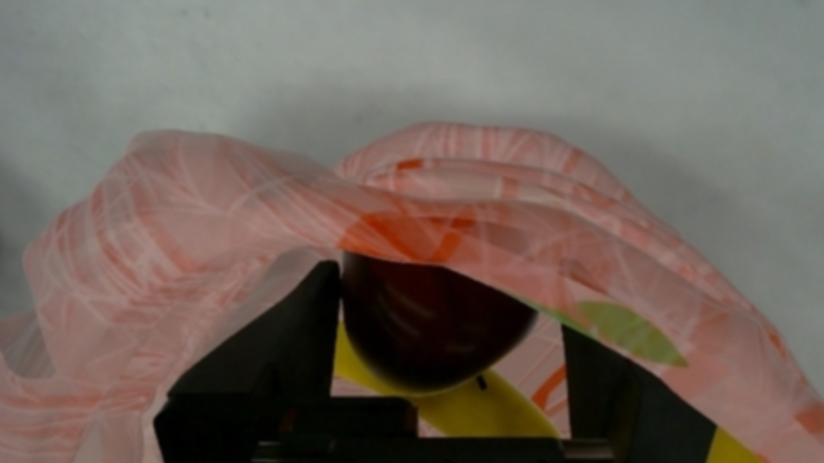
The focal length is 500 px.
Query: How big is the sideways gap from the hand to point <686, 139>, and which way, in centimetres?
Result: From here, 9.4cm right.
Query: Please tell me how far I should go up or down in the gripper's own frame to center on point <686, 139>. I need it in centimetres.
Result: You need 5.6cm up.
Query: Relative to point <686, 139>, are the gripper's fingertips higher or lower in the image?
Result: The gripper's fingertips are lower in the image.
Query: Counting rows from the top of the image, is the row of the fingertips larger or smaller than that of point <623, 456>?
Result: The row number is smaller for the fingertips.
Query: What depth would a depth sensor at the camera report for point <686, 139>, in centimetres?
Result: About 19.7cm.
